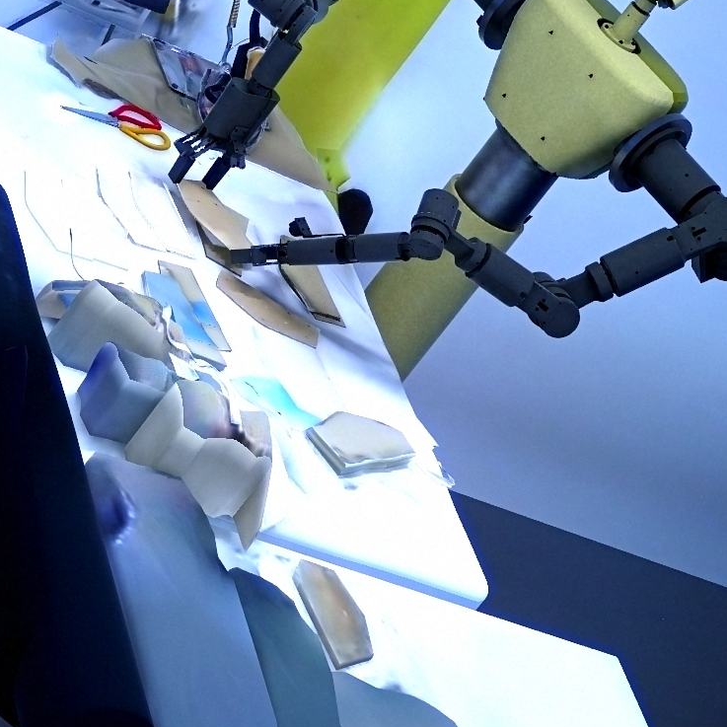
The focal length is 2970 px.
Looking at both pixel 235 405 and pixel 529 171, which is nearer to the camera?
pixel 235 405

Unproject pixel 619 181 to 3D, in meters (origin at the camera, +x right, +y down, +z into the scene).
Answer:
(0.430, -0.305, 4.977)

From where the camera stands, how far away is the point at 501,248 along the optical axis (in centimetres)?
516.0

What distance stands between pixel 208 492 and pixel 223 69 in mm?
1212

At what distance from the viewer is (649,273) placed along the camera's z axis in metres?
4.810

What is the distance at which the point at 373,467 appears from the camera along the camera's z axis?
180.48 inches

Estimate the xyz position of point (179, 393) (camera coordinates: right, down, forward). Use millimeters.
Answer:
(-258, 41, 4145)

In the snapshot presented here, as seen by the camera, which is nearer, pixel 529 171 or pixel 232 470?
pixel 232 470

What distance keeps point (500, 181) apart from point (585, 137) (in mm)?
199

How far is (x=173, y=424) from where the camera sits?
13.472ft

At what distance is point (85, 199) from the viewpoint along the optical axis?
15.408 feet

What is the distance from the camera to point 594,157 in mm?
4988

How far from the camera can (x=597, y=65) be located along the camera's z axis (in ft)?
16.162

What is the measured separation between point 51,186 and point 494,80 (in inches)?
33.20

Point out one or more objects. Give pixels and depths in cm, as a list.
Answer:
- flat tan panel [197, 200]: 486.9 cm
- tan cloth [131, 66]: 522.8 cm

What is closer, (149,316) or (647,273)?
(149,316)

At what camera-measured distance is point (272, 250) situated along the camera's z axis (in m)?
4.852

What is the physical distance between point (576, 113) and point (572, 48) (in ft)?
0.357
